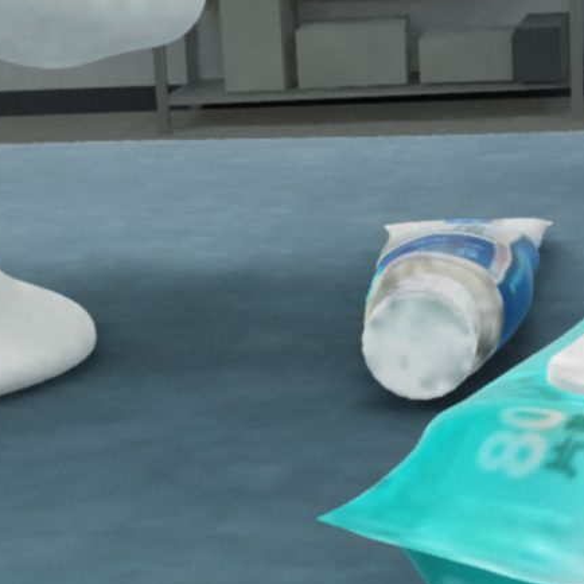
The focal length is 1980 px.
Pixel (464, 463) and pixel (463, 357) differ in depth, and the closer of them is pixel (464, 463).
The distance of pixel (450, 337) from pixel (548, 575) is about 0.171 m.
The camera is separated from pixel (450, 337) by 0.507 m.
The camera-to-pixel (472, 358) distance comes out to 0.508 m.
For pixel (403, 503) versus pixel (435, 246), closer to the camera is pixel (403, 503).
